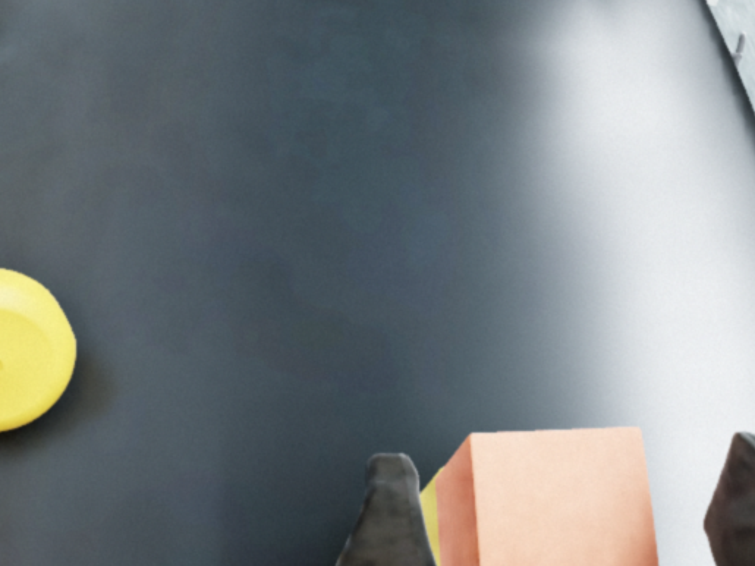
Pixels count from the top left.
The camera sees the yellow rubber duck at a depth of 0.179 meters.
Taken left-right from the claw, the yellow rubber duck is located 0.121 meters left.
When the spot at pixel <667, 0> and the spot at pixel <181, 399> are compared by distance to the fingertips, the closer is the spot at pixel <181, 399>.
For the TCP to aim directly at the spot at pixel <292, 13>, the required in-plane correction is 0.048 meters left and 0.087 meters up.
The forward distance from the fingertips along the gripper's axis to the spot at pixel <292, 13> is 0.191 meters.
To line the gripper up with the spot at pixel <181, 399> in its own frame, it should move 0.079 meters left and 0.023 meters down.
